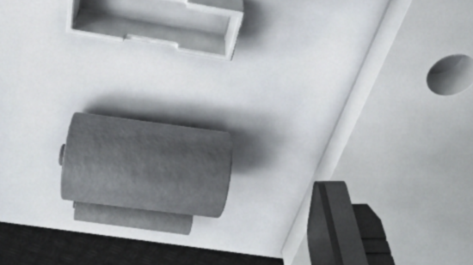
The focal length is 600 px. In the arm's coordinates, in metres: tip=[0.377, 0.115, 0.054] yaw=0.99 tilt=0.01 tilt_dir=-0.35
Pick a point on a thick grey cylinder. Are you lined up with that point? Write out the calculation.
Thick grey cylinder: at (188, 183)
Where the gripper would land: (166, 43)
Offset right in the image ≈ 0.009 m
Offset up in the image ≈ -0.039 m
Image right, in the arm's axes = (cos(yaw), sin(yaw)) = (cos(0.99), sin(0.99)) = (0.549, 0.836)
Image up, in the arm's axes = (-sin(yaw), cos(yaw)) = (-0.836, 0.549)
Move = offset right · image right + offset up · image up = 0.009 · (0.549, 0.836) + (-0.039) · (-0.836, 0.549) = (0.038, -0.014) m
New position = tip + move = (0.377, 0.115) + (0.038, -0.014) = (0.415, 0.101) m
Distance to move = √(0.038² + (-0.014)²) = 0.040 m
Lined up (within 0.02 m)? 0.040 ≥ 0.02, so no
